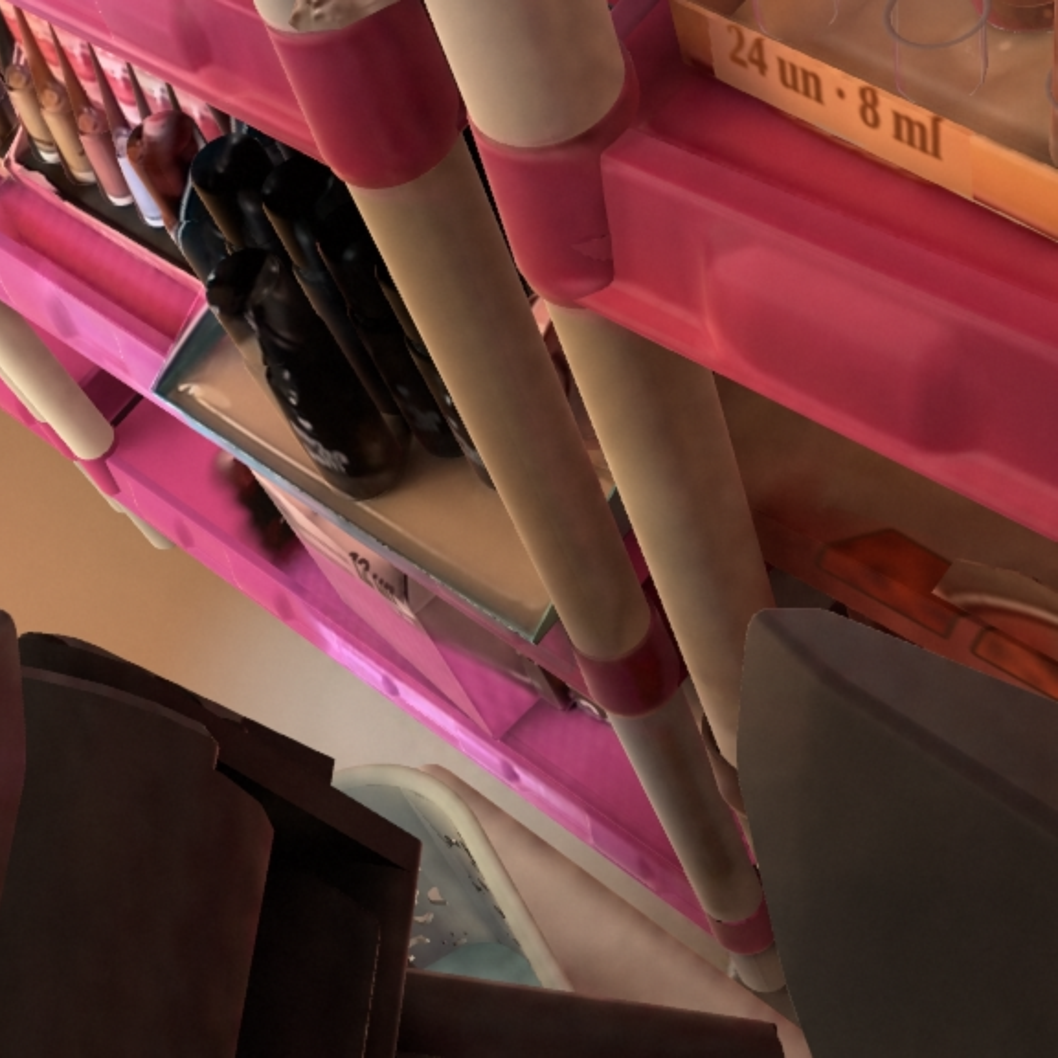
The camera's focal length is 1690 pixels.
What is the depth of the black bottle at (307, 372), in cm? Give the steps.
Real size ≈ 3.4 cm
Endpoints: (266, 400), (341, 350)
Apparent size = √((341 - 266)² + (400 - 350)²) = 90 px
Depth = focal length · real size / apparent size = 1690 · 3.4 / 90 = 63.8 cm
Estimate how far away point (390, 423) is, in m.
0.70
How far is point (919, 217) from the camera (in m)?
0.29
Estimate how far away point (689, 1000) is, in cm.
47.8
